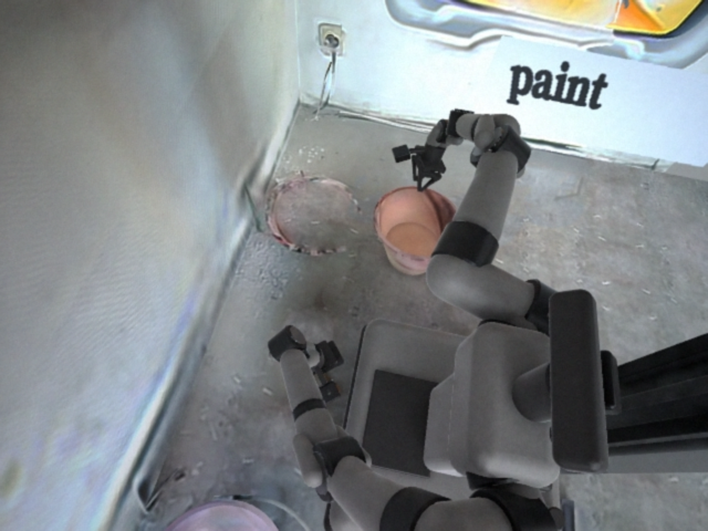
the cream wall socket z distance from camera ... 130 centimeters.
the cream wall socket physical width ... 9 centimeters.
